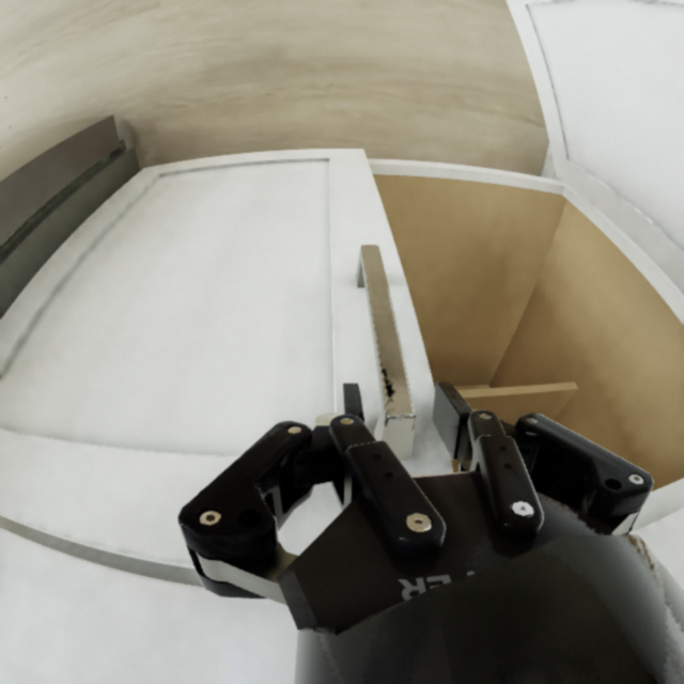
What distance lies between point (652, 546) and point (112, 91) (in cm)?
93.3

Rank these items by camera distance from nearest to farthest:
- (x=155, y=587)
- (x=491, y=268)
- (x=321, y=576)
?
(x=321, y=576) → (x=155, y=587) → (x=491, y=268)

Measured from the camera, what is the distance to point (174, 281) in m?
0.272

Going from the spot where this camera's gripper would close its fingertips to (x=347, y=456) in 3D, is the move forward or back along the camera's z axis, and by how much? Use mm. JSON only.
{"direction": "back", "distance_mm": 71}

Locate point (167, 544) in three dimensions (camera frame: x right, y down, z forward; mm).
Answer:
(-79, 91, 128)

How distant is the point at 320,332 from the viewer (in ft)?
0.756

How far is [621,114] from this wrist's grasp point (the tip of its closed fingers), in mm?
445

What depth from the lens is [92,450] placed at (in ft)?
0.513

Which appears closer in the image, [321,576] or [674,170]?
[321,576]

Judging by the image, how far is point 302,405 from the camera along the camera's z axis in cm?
19.1

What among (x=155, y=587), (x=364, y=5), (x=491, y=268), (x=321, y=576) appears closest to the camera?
(x=321, y=576)

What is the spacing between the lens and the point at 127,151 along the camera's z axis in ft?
1.725

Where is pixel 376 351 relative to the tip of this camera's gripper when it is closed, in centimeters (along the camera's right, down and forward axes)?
(-0.9, -2.4, 0.2)

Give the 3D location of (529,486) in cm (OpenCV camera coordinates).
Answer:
(4.8, 3.7, 7.6)

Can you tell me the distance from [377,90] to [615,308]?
55.6 centimetres

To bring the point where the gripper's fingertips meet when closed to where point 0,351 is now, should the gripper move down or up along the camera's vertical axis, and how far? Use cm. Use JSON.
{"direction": "up", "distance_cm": 2.1}

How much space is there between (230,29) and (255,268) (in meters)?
0.522

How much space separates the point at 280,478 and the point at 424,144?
68.3cm

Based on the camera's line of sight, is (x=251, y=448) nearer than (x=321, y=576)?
No

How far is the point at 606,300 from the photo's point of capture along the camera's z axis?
465 mm

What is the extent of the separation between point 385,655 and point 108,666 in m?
0.153

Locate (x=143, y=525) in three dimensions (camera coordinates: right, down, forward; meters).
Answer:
(-0.093, 0.086, 0.132)

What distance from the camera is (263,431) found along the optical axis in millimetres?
179

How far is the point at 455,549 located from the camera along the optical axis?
0.216 ft

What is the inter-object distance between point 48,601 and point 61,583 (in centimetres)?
1.4

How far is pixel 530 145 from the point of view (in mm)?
593

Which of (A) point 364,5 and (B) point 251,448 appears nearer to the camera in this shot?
(B) point 251,448
